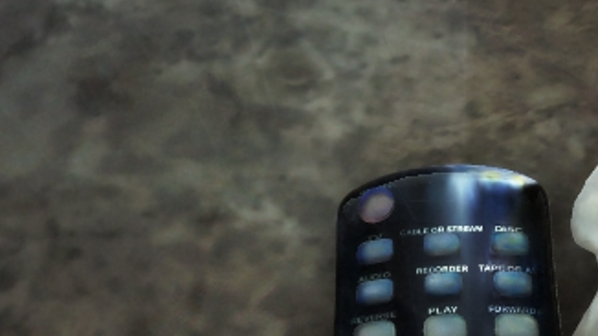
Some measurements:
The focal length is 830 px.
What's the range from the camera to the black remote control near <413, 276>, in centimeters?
Approximately 17.2 centimeters.

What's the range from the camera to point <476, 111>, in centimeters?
Approximately 21.7 centimeters.

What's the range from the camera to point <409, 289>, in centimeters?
Approximately 17.1 centimeters.

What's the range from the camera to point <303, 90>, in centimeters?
Approximately 23.0 centimeters.

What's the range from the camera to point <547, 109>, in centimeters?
Approximately 21.4 centimeters.

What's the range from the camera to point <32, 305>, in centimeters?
Approximately 21.0 centimeters.

